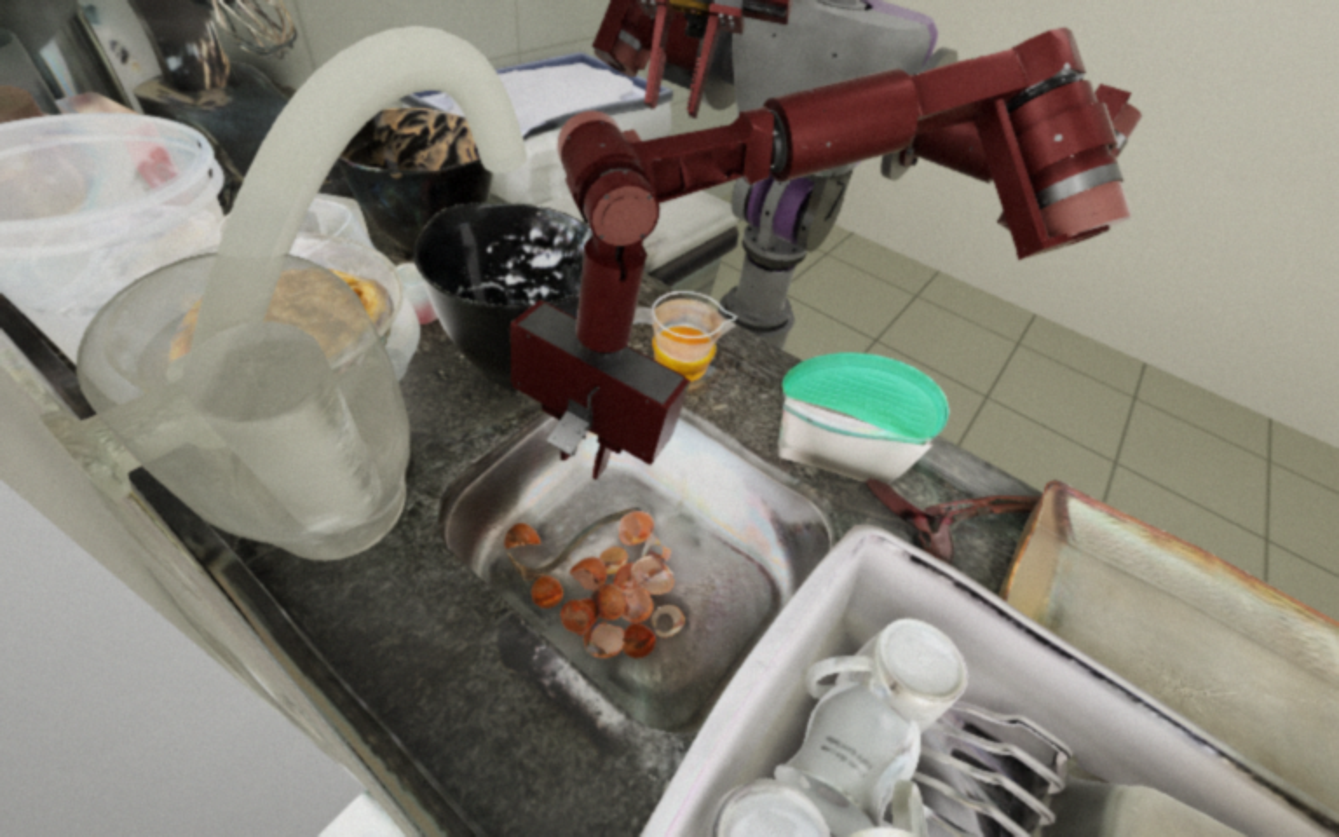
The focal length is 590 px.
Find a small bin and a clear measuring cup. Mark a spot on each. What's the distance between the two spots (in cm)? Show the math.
Small bin: at (886, 428), depth ≈ 63.8 cm
Clear measuring cup: at (675, 314), depth ≈ 82.3 cm
Difference across the image ≈ 27.5 cm
Depth difference = 82.3 - 63.8 = 18.5 cm
Total distance = sqrt(difference across the image^2 + depth difference^2) = sqrt(27.5^2 + 18.5^2) = 33.1 cm
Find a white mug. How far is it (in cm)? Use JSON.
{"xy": [888, 663], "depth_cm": 46.3}
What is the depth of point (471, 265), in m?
0.785
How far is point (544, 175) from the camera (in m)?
1.485
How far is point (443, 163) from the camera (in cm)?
99.0
